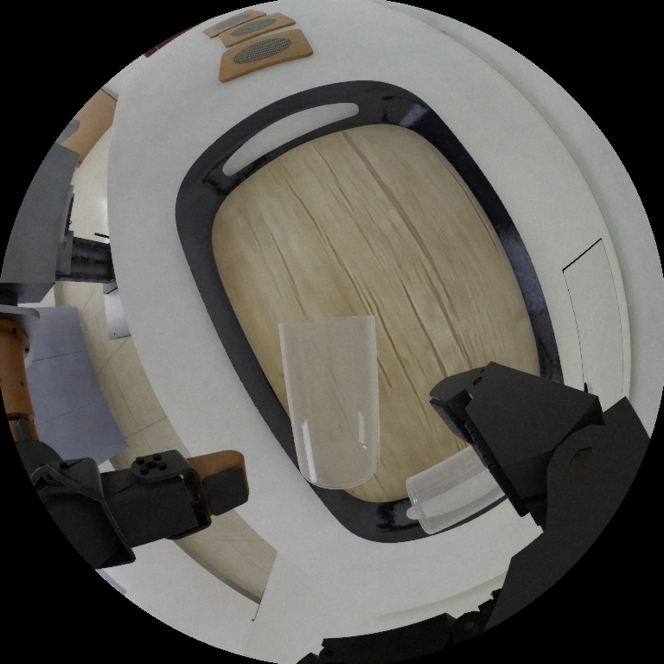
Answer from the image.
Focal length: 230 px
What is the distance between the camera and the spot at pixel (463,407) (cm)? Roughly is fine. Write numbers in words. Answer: Seven centimetres.
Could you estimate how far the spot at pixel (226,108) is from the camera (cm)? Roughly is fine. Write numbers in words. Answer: Eighteen centimetres.
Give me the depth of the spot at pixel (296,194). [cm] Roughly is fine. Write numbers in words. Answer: Eighteen centimetres.
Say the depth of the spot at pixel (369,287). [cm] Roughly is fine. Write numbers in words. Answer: Nineteen centimetres.
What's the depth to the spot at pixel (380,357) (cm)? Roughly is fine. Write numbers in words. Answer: Nineteen centimetres.
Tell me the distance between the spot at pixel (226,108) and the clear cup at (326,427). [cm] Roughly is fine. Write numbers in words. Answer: Thirty-eight centimetres.
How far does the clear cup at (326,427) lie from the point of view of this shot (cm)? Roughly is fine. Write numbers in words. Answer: Thirteen centimetres.
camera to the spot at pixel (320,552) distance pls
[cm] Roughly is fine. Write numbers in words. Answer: Twenty-three centimetres.
